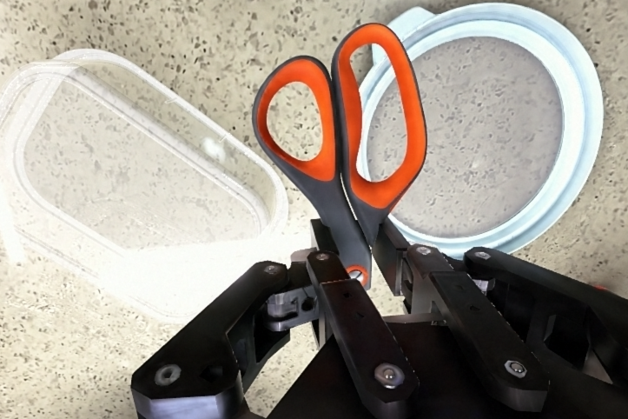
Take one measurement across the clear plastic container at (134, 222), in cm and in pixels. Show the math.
True span ≈ 13.3 cm
Edges: (75, 275), (178, 95)
Apparent span = √((178 - 75)² + (275 - 95)²) = 207 px
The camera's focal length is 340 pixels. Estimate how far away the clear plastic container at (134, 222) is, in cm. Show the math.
Distance = focal length · true span / apparent span = 340 · 13.3 / 207 = 21.8 cm
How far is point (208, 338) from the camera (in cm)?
8.5
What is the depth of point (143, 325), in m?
0.292
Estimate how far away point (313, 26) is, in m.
0.233
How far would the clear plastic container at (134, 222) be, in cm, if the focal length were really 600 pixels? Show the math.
Distance = focal length · true span / apparent span = 600 · 13.3 / 207 = 38.6 cm
